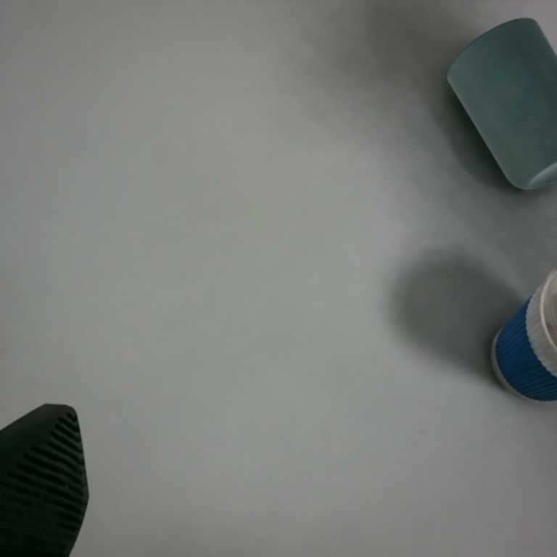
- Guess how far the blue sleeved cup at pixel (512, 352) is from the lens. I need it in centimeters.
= 40.7
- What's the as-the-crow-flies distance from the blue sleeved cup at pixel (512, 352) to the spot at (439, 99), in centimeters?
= 21.5
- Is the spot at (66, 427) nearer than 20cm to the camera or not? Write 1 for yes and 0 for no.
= 1
